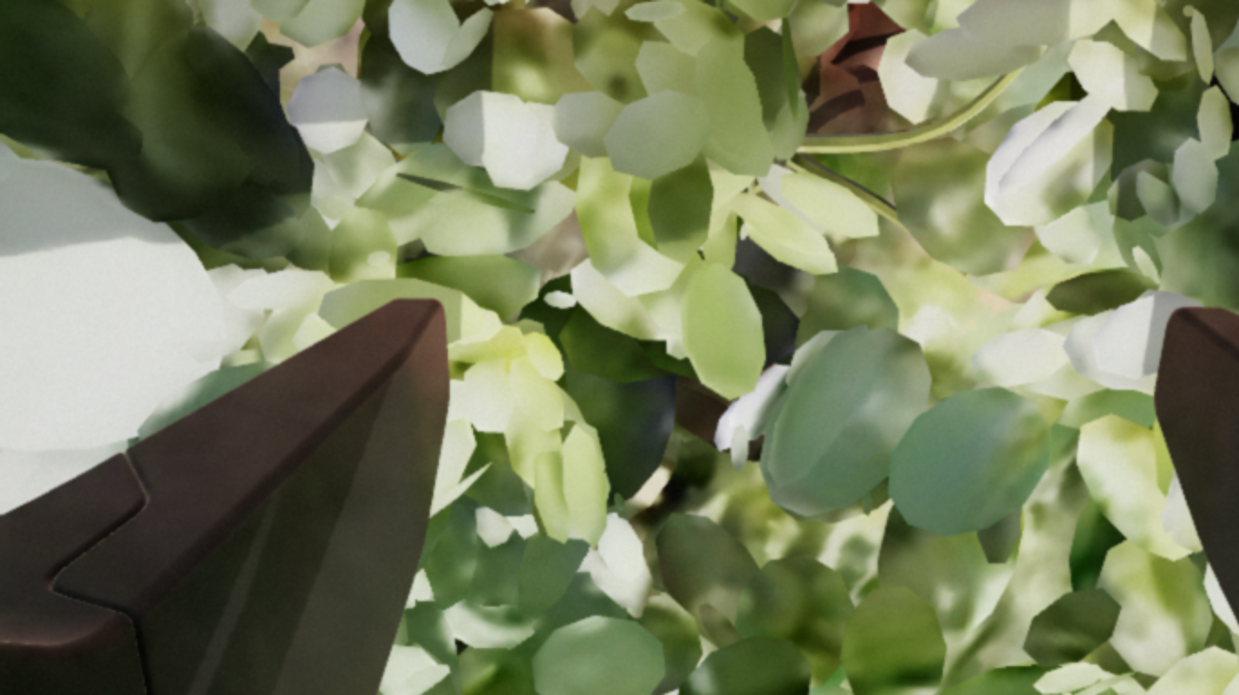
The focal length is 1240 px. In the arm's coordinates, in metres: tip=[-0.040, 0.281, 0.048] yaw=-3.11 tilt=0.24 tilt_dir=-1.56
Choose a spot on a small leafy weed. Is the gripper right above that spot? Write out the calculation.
Small leafy weed: at (820, 278)
Where the gripper would land: (756, 235)
Error right in the image ≈ 0.011 m
Error up in the image ≈ -0.008 m
Image right, in the arm's axes = (cos(yaw), sin(yaw)) = (cos(-3.11), sin(-3.11)) = (-1.000, -0.032)
Image up, in the arm's axes = (-sin(yaw), cos(yaw)) = (0.032, -1.000)
Move = error right × image right + error up × image up = 0.011 × (-1.000, -0.032) + (-0.008) × (0.032, -1.000) = (-0.011, 0.008) m
Target = tip + move = (-0.040, 0.281) + (-0.011, 0.008) = (-0.051, 0.289) m
Length of the move = √((-0.011)² + 0.008²) = 0.014 m
Lined up (within 0.02 m)? 0.014 < 0.02, so yes
